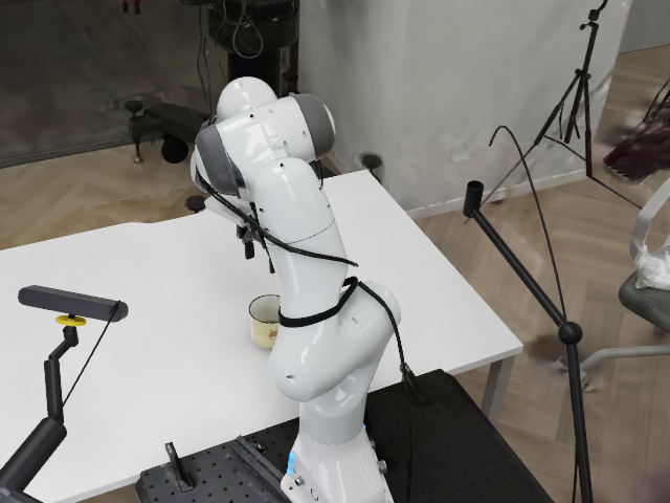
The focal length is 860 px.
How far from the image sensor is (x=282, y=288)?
1.289 metres

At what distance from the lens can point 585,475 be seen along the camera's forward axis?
143.9 centimetres

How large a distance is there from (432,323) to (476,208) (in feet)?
1.532

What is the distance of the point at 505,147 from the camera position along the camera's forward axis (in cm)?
355.4

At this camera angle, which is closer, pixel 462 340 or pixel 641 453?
pixel 462 340

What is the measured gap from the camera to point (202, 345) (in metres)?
1.941

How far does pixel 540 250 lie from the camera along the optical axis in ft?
11.338

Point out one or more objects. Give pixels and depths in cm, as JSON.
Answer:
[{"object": "gray chair", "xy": [648, 306], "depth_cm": 258.3}]

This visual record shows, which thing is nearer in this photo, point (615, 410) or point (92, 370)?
point (92, 370)

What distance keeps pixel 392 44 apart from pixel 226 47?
0.597 m

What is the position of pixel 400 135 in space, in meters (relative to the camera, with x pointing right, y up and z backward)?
(0.250, 0.442, -3.278)

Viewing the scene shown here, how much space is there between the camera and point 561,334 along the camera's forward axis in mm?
1448

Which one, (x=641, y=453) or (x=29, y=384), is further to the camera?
(x=641, y=453)

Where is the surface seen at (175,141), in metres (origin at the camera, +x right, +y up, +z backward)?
(-0.697, 0.477, -3.742)

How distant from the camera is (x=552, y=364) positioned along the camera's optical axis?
116.77 inches

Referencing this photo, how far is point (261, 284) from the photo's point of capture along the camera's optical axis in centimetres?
211.6

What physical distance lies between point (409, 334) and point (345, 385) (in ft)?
2.064

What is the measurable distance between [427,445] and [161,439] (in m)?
0.533
